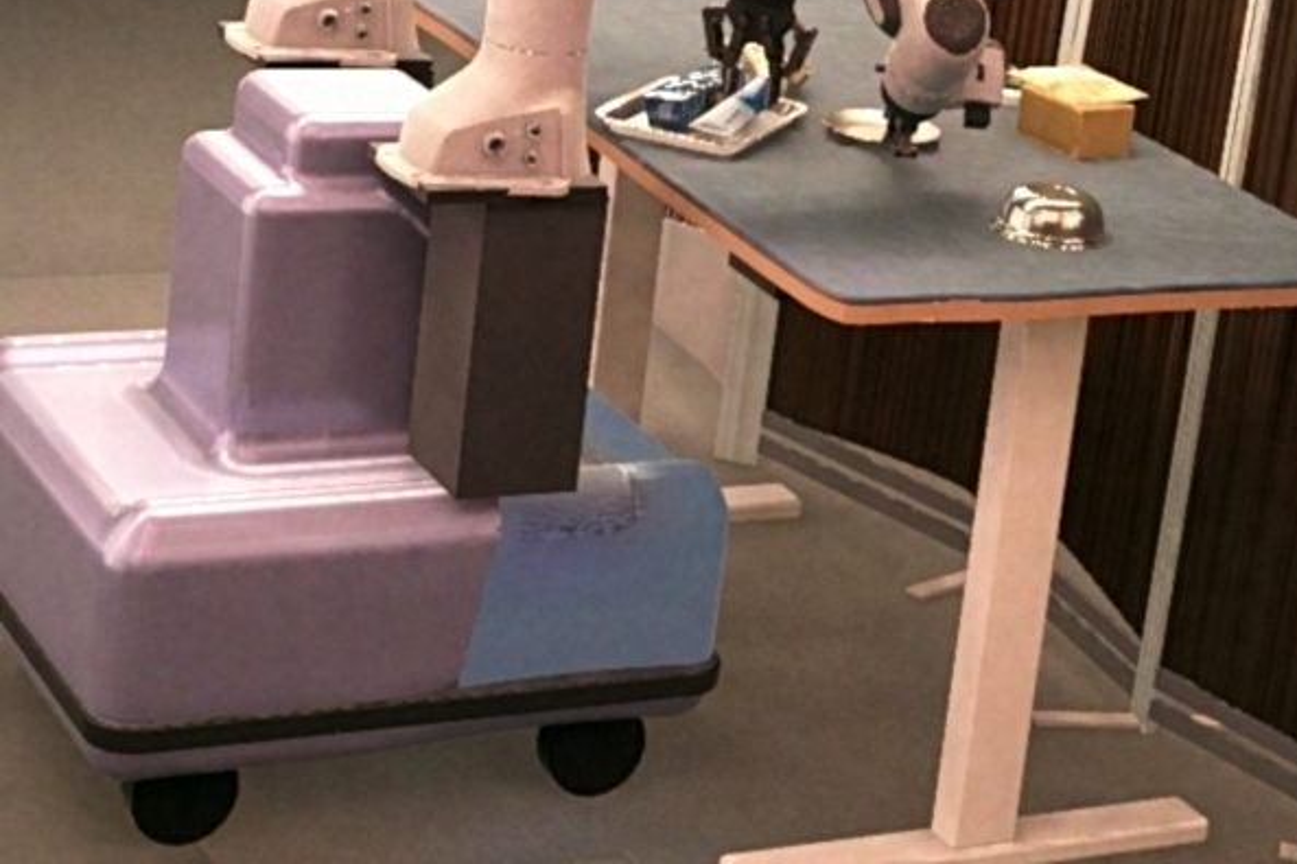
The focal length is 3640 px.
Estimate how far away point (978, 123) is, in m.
3.955
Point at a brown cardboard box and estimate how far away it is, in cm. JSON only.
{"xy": [1075, 141], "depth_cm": 419.1}
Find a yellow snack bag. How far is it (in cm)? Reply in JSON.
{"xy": [1083, 86], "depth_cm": 424.0}
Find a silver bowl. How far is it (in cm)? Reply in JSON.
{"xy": [1070, 208], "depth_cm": 383.9}
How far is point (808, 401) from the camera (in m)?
5.112
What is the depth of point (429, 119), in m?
3.757
